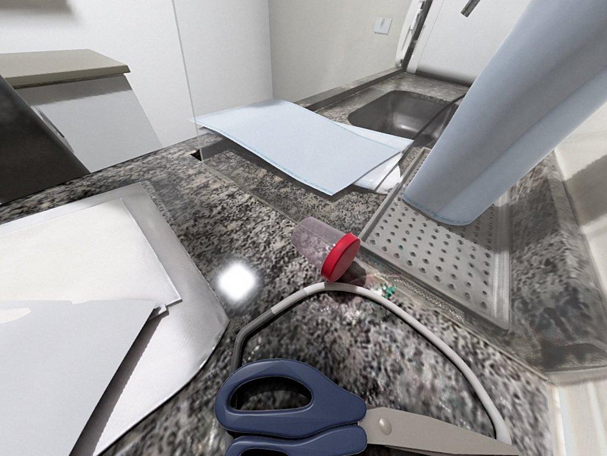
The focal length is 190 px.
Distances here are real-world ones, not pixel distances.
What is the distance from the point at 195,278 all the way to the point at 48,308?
0.343ft

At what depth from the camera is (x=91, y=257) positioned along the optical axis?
18.1cm

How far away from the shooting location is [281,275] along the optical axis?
0.663ft

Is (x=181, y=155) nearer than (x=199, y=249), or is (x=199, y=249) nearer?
(x=199, y=249)

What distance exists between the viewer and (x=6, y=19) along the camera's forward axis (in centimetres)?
81.6

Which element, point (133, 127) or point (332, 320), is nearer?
point (332, 320)

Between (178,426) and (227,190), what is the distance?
250 millimetres

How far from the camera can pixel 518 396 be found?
0.150m

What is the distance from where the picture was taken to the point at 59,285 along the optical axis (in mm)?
163

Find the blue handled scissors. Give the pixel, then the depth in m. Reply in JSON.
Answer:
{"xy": [385, 427], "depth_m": 0.120}

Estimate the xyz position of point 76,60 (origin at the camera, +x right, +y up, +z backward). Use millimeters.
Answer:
(-1018, 752, -839)

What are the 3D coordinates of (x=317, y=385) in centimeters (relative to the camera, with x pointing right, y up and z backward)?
(1.0, -11.0, -13.0)

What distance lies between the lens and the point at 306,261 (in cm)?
21.5

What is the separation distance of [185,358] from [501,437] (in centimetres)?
23.0

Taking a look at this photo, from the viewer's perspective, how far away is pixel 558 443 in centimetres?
13.2

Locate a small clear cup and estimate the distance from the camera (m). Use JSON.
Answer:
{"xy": [312, 235], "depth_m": 0.186}

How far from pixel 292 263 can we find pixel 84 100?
127.2cm

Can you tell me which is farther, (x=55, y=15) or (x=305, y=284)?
(x=55, y=15)

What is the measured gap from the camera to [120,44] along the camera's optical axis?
43.09 inches

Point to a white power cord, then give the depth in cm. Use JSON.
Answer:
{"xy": [500, 431], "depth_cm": 12.9}
